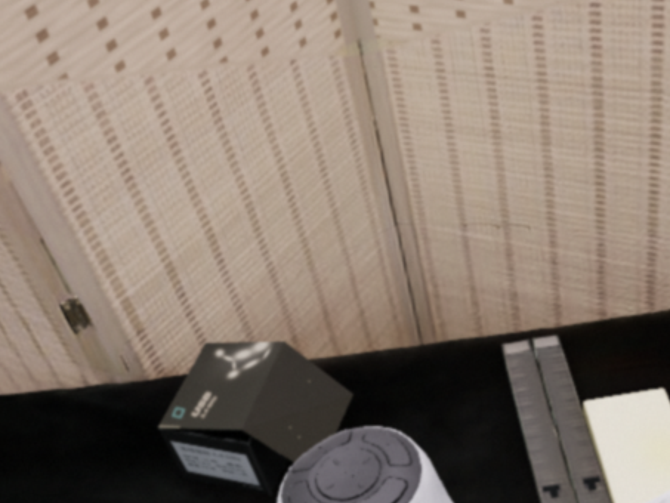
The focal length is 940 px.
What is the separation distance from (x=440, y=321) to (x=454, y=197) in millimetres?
281

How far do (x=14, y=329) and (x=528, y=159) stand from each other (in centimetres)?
68.3

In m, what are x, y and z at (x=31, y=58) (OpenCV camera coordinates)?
(-0.277, -0.176, 0.853)

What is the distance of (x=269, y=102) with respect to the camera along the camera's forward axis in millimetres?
1131

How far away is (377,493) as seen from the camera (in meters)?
0.424

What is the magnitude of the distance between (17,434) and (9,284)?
0.547 ft

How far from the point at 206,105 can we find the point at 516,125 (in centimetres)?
39.9

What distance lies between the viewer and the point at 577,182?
119.5cm

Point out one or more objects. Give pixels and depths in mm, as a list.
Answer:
- dark grey box [219, 425]: 841 mm

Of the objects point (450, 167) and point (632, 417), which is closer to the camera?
point (632, 417)

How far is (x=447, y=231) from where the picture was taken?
1.384 meters

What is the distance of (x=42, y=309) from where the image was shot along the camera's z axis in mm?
1056

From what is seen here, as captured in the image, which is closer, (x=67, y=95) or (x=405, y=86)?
(x=67, y=95)

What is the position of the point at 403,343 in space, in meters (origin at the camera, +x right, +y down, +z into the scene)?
(0.113, 0.153, 1.548)

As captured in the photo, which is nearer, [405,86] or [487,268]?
[405,86]

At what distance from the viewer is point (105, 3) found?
2.957 feet

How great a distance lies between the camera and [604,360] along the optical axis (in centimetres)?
93.8

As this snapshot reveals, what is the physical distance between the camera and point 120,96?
3.111ft
